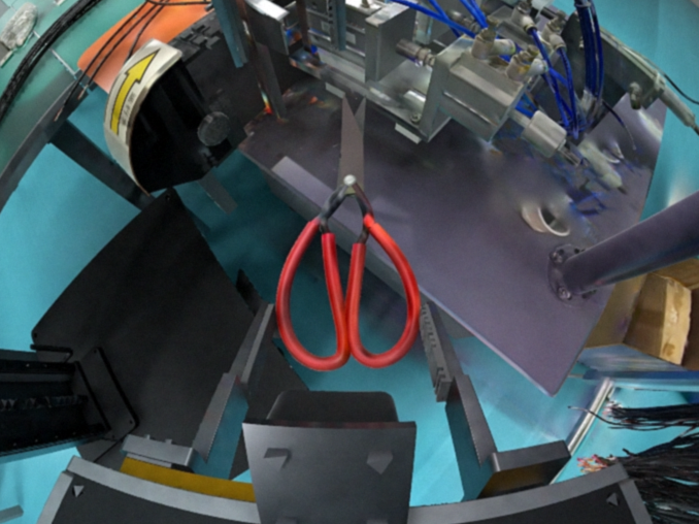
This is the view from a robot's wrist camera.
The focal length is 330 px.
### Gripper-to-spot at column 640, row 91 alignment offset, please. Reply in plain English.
Approximately 10.3 inches right and 6.0 inches up.

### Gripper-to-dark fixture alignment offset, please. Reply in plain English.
Approximately 5.4 inches left and 7.2 inches up.

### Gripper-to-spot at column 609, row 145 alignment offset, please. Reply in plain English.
Approximately 13.7 inches right and 3.5 inches up.

